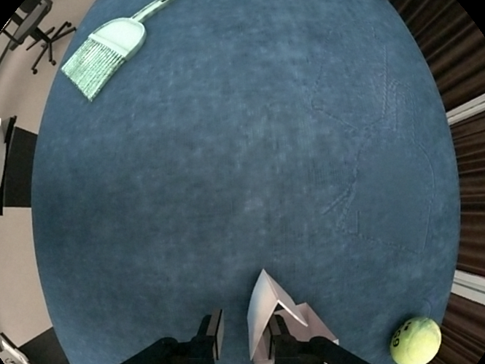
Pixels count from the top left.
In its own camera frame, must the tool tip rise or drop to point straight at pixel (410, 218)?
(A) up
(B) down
A
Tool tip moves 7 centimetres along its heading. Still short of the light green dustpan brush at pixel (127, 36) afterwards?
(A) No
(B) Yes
A
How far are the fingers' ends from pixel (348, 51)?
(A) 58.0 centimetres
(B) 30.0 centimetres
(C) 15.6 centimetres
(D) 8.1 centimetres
B
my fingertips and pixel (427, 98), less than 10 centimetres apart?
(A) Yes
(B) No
B
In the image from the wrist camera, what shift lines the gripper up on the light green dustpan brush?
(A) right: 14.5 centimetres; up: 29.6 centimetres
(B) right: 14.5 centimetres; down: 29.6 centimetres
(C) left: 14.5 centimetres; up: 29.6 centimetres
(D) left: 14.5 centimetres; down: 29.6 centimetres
C
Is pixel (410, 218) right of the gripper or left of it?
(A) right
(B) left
A
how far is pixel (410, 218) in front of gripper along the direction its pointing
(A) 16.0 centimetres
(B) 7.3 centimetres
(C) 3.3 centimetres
C
